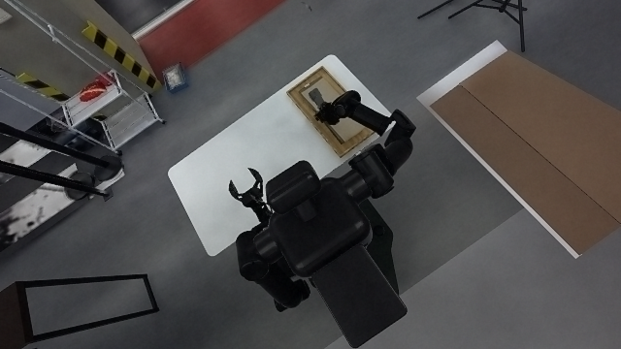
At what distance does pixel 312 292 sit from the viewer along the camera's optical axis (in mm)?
1997

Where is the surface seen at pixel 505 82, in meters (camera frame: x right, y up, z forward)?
(1.536, 0.724, 2.169)

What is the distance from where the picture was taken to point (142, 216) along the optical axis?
2463mm

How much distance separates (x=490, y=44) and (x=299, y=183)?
2.481m

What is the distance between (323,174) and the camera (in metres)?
1.415

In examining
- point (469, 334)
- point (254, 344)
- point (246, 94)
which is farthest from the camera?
point (246, 94)

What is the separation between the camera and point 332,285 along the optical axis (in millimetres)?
640

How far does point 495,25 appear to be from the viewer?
2341 mm

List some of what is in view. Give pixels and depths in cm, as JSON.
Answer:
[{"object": "wooden tray", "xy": [294, 95], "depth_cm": 157.6}, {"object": "light stand", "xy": [519, 21], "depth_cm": 213.1}, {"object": "rack", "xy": [106, 101], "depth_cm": 232.6}]

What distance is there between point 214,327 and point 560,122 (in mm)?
2959

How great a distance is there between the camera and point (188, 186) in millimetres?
1541

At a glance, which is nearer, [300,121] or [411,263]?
[300,121]

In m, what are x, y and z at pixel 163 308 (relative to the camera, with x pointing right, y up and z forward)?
(-1.165, -1.065, 2.177)

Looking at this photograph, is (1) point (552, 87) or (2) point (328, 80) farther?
(1) point (552, 87)

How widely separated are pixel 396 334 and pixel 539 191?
4.552ft

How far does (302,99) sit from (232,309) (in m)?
1.628

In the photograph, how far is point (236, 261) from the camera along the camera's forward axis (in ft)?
7.138

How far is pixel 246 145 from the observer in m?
1.547
